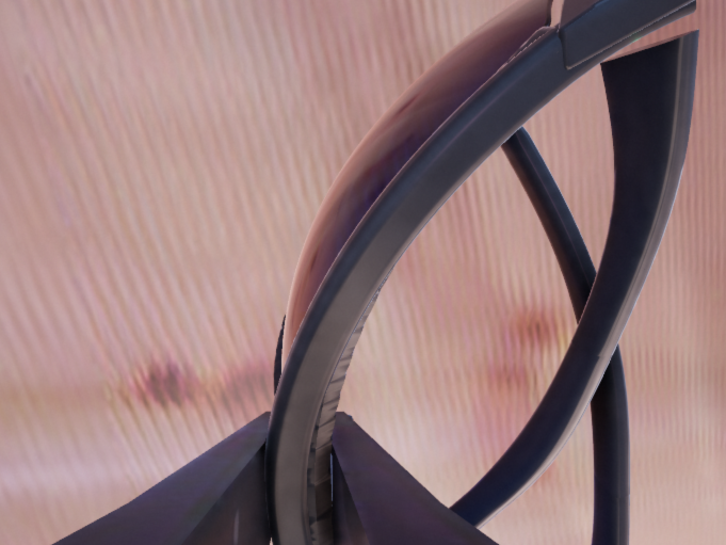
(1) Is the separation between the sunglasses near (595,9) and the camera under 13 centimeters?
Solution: yep
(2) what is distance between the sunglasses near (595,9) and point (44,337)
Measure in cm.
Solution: 17.2 centimeters
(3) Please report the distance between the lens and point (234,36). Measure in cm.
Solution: 18.2 centimeters
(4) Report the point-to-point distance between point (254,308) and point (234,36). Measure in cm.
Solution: 7.2 centimeters
